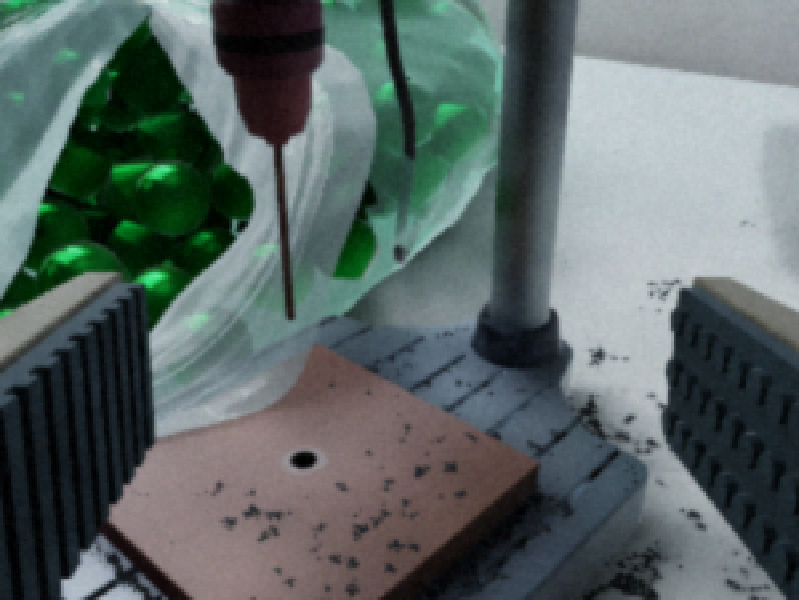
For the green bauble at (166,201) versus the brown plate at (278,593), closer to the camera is the brown plate.
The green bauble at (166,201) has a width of 3.6 centimetres.
